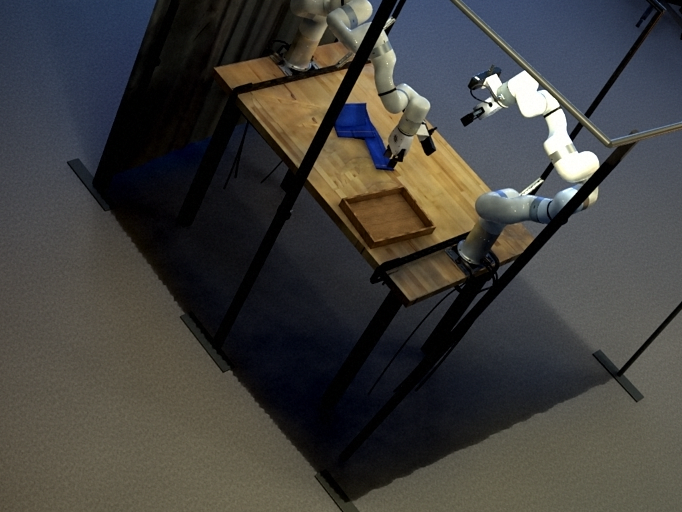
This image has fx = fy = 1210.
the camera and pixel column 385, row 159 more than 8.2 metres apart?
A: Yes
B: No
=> B
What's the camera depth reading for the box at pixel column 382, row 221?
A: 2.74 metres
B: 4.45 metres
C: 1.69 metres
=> B
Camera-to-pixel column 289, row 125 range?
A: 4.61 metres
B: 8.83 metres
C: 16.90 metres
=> A
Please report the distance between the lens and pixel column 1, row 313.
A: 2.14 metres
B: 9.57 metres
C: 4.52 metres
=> C
